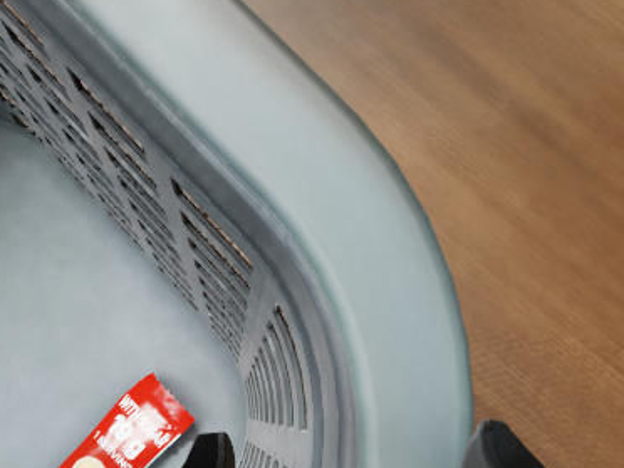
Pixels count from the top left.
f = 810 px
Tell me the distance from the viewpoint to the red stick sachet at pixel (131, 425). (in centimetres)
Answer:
35.9 cm.
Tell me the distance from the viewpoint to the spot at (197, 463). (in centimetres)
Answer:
10.1 cm.
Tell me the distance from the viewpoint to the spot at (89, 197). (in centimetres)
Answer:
37.8 cm.
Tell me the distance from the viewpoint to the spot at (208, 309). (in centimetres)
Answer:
31.1 cm.
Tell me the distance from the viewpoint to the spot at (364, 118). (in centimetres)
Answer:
42.9 cm.
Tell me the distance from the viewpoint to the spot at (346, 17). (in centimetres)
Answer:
44.1 cm.
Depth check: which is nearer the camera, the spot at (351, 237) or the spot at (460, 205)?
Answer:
The spot at (351, 237).
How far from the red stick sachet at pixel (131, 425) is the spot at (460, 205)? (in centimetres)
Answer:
19.6 cm.
